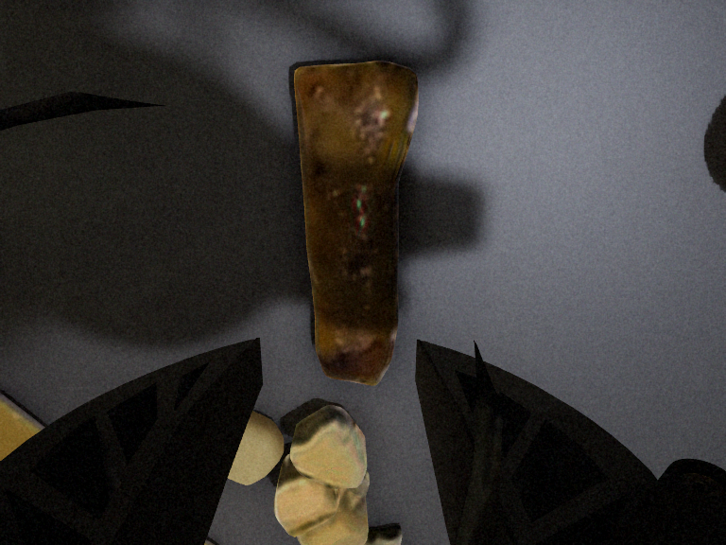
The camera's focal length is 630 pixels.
Query: camera to the glossy brown slab at [349, 99] distance pls
Use inches. No need to be exact.
Result: 6
Query: I'm checking: the point at [210, 486] further than 2 inches from the camera? Answer yes or no.
Result: Yes
Query: Give the depth of the point at [368, 203] relative to the camera. Use inches. No need to be exact.
Result: 6
Query: Say the depth of the point at [284, 532]. Use inches. No need to be exact.
Result: 8
Query: Judging by depth only, is the point at [699, 20] nearer to the viewer than the point at [54, 241]? Answer yes or no.
Result: Yes
Query: Work out how far the glossy brown slab at [349, 99] is from the point at [699, 20]. Use inches. No need to be exact.
Result: 3
Query: The point at [210, 486] to the point at [497, 208], how far in inches? No need to be exact.
Result: 4
Query: What distance separates the point at [169, 302] from the camera in inches? No need to be exact.
Result: 7
